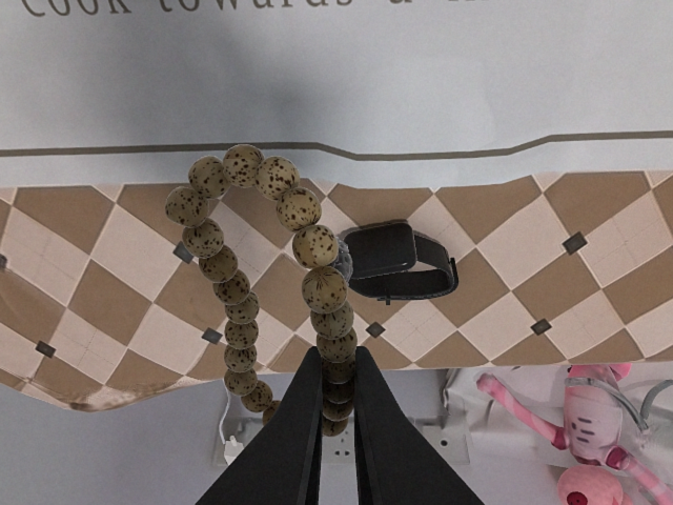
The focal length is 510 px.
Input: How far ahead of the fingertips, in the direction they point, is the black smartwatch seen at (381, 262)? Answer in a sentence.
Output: The axial distance from the jaws to the black smartwatch seen at (381, 262) is 13 cm.
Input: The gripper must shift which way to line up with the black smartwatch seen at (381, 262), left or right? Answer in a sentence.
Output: Compared with the jaws, the black smartwatch seen at (381, 262) is off to the right.
